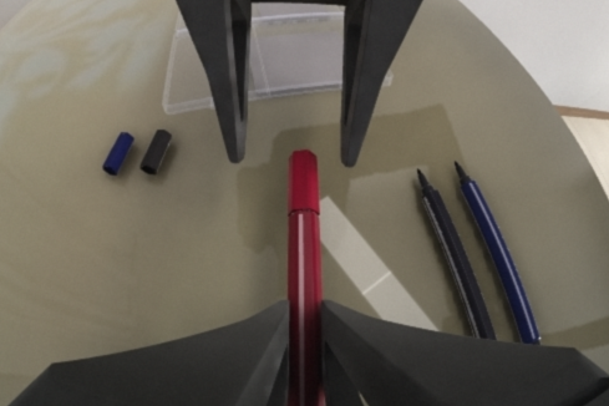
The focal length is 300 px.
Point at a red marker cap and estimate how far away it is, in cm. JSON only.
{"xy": [300, 197], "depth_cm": 10.5}
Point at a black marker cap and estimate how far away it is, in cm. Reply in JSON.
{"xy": [153, 153], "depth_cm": 15.6}
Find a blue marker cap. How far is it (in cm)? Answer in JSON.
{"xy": [122, 151], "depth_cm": 16.0}
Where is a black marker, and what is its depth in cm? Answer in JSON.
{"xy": [461, 268], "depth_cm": 12.5}
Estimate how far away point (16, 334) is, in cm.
10.2
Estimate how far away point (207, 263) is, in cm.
13.5
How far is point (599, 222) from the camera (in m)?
0.147
